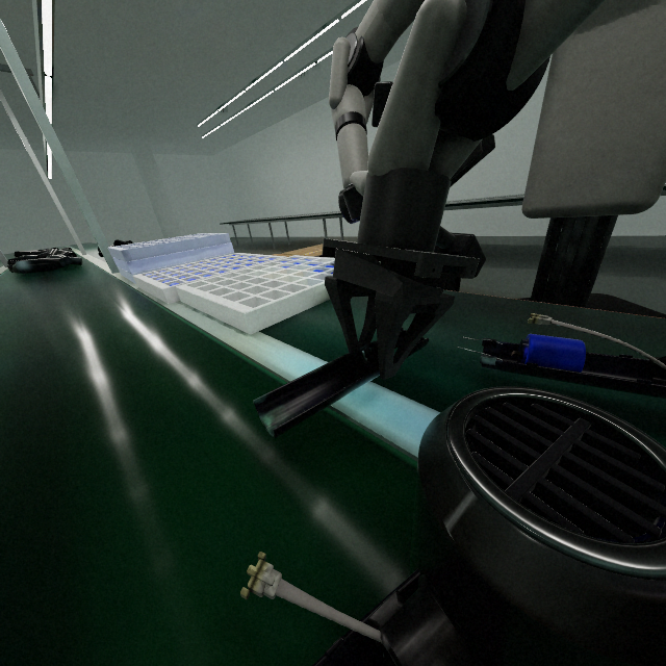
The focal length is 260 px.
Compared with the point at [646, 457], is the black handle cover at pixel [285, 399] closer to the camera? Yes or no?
no

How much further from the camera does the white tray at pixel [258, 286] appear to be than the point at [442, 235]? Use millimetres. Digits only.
295

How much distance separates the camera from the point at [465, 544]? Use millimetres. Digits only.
66

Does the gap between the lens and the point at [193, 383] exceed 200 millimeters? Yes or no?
yes

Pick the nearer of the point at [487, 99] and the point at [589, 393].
point at [487, 99]

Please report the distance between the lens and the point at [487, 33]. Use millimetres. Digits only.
110

